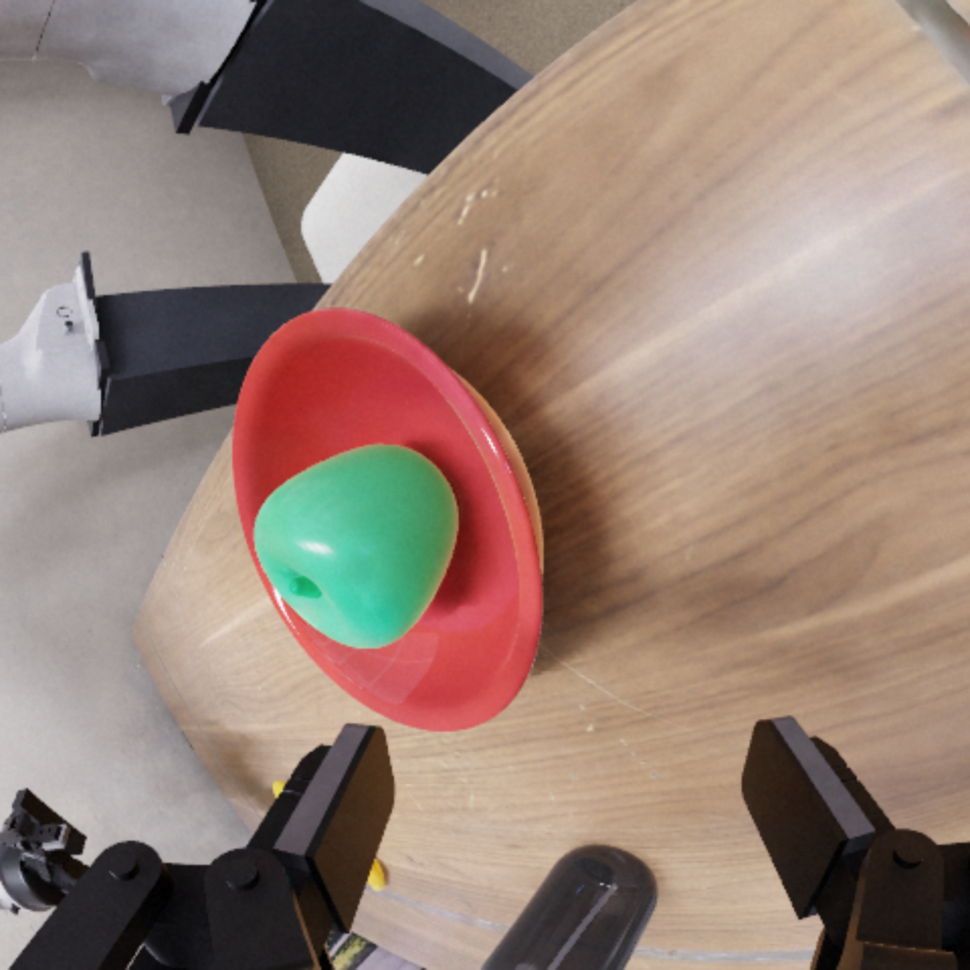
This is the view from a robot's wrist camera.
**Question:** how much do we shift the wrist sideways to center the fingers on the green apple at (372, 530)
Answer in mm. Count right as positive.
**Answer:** -58

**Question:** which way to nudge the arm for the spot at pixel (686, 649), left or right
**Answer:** right

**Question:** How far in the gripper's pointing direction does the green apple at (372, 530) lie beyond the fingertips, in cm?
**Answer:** 6.3

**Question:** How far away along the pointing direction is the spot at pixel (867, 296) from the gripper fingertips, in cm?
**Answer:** 4.5

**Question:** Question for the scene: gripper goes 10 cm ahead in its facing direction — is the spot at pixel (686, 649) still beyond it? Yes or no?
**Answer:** no

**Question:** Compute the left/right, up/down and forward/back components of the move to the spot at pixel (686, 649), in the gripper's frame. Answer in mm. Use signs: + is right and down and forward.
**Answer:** (47, 20, 84)

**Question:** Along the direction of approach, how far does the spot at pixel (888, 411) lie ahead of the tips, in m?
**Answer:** 0.045

